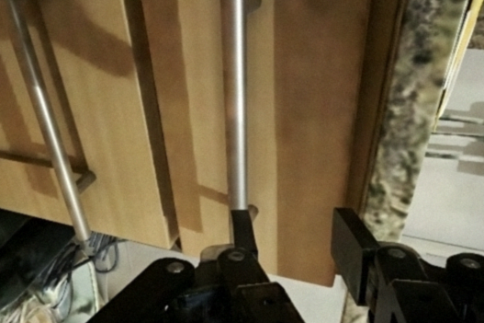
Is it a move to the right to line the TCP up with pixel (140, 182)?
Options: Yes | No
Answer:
No
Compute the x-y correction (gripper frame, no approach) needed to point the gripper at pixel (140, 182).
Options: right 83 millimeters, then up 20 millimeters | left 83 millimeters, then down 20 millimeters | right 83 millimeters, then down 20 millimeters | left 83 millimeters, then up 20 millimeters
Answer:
left 83 millimeters, then down 20 millimeters
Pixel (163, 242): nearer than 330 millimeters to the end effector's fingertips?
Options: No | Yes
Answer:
Yes
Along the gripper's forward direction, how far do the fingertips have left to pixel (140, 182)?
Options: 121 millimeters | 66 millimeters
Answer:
121 millimeters
